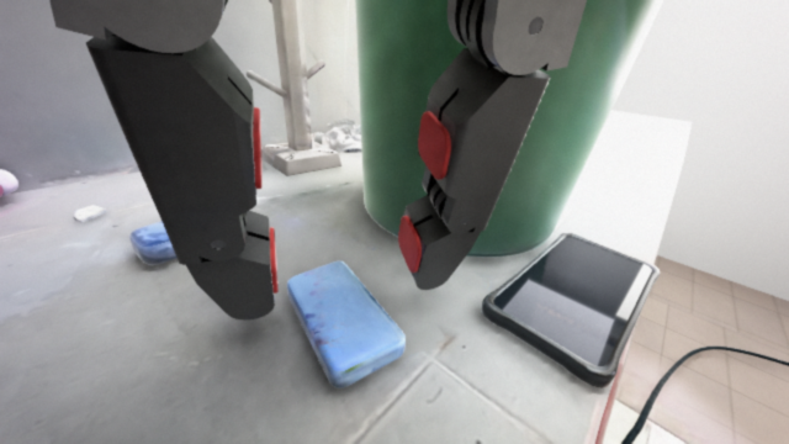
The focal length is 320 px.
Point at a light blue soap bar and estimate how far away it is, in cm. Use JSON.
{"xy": [332, 297], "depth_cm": 22.2}
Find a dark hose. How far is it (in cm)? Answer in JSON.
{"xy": [650, 403], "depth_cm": 109.2}
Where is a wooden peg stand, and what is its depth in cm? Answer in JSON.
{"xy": [292, 36], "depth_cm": 41.8}
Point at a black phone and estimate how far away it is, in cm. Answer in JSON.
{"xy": [584, 320], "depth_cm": 23.1}
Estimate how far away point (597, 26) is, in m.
0.209
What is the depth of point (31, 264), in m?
0.256
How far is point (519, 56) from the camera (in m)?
0.123
